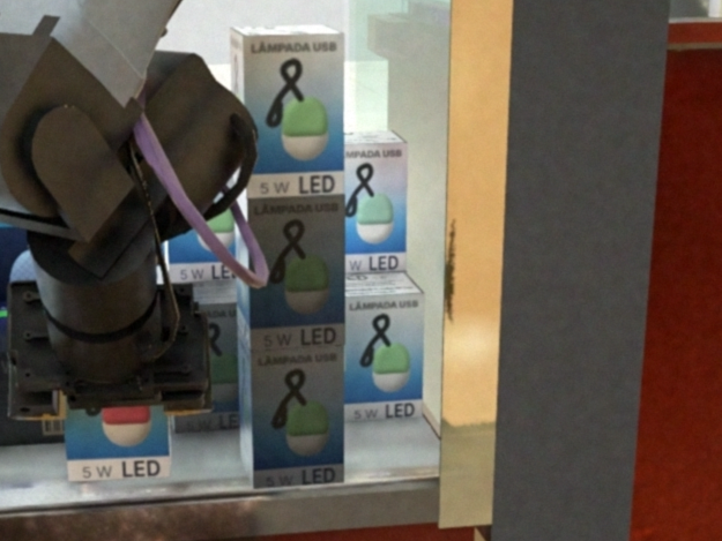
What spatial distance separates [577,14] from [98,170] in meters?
0.257

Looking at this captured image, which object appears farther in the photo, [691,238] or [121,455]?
[691,238]

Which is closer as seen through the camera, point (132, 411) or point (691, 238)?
point (132, 411)

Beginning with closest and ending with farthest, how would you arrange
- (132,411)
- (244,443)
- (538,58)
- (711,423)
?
(538,58) → (132,411) → (244,443) → (711,423)

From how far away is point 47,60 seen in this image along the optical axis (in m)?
0.542

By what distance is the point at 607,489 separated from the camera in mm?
405

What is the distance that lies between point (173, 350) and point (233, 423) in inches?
10.01

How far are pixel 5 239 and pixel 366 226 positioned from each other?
0.279m

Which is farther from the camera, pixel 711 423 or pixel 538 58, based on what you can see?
pixel 711 423

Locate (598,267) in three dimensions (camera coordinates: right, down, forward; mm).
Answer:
(68, -1, 389)

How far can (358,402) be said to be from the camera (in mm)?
953

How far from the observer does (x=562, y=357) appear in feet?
1.303

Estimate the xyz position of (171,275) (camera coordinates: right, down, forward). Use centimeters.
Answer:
(-13.7, 0.3, 96.4)

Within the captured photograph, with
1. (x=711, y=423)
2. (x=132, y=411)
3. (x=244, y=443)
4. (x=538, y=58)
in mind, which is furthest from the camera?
(x=711, y=423)

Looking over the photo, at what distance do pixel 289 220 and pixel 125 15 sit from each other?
24.4 centimetres

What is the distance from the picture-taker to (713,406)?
36.35 inches

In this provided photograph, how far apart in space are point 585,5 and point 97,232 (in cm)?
29.0

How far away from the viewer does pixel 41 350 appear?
0.684 m

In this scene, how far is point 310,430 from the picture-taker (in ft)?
2.744

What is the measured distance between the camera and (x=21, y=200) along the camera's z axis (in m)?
0.542

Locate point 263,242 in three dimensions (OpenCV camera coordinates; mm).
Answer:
(-58, -16, 799)

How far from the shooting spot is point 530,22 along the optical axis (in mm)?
374

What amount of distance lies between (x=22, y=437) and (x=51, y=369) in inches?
9.75
